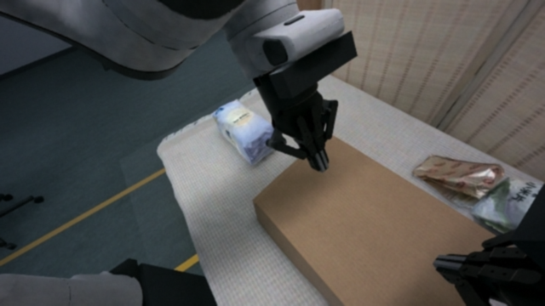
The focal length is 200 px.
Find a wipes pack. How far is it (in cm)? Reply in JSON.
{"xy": [240, 118], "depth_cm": 57.8}
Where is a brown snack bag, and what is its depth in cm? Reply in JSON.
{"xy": [456, 179], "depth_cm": 43.1}
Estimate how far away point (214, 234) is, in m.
0.487
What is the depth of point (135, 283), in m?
0.422
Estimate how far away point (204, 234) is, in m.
0.490
